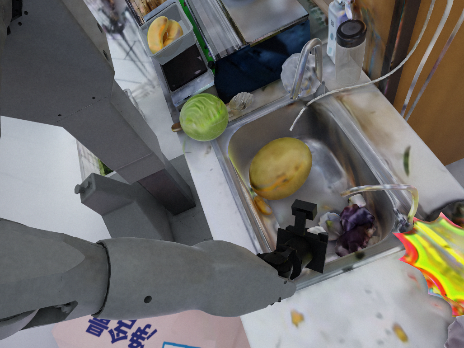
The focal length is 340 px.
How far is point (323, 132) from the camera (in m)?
1.062
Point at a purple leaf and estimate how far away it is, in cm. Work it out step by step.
Pixel: (357, 242)
Opposite edges: (334, 248), (375, 229)
Size in the image = sqrt((375 - 334)**2 + (248 - 229)**2) = 45 px
Real size ~ 11.9 cm
Depth = focal length * real size / size in the image = 340 * 11.9 / 45 = 89.9 cm
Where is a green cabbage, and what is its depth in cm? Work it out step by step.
Pixel: (200, 113)
Opposite edges: (187, 100), (221, 134)
Size in the image = sqrt((221 - 187)**2 + (134 - 100)**2) = 48 px
Real size ~ 13.5 cm
Depth = focal length * real size / size in the image = 340 * 13.5 / 48 = 95.6 cm
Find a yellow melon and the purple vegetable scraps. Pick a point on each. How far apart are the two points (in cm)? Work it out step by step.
Yellow melon: at (294, 164), depth ~ 97.5 cm
Purple vegetable scraps: at (349, 212), depth ~ 95.9 cm
Difference in the image plane ~ 20.3 cm
Depth difference = 97.5 - 95.9 = 1.6 cm
Straight-line distance = sqrt(difference in the image plane**2 + depth difference**2) = sqrt(20.3**2 + 1.6**2) = 20.4 cm
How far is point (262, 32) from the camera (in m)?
0.917
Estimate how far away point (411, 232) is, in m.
0.721
